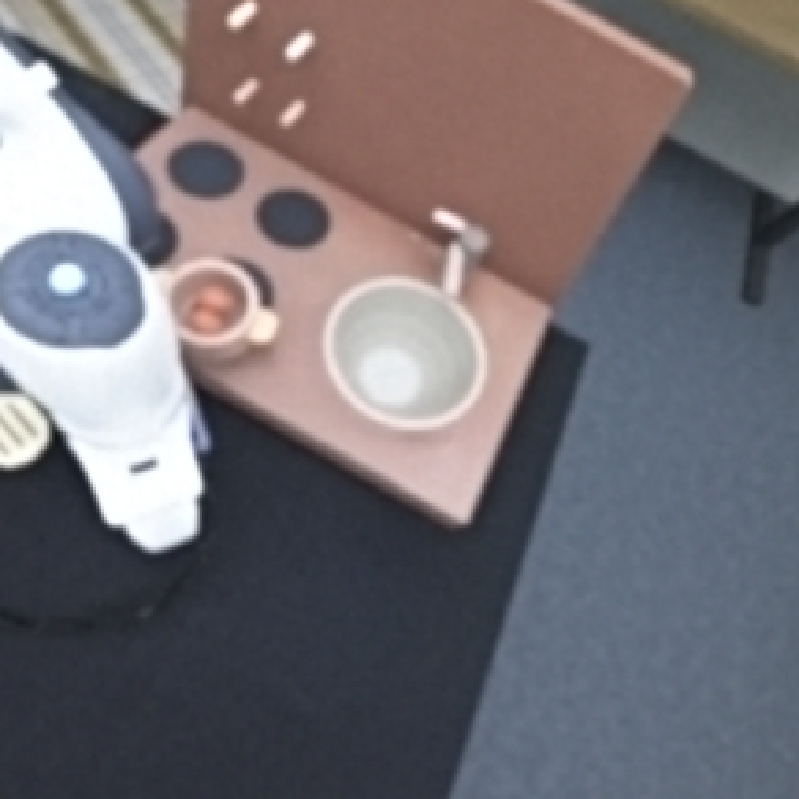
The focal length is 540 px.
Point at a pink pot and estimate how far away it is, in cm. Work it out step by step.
Pixel: (201, 274)
Opposite edges: (198, 260), (235, 355)
Apparent span = √((235 - 198)² + (355 - 260)²) = 102 px
Actual span ≈ 10.7 cm
Distance = focal length · actual span / apparent span = 540 · 10.7 / 102 = 56.6 cm
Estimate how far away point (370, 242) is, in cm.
72.2
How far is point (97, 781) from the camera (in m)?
0.458
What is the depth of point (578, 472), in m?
1.537
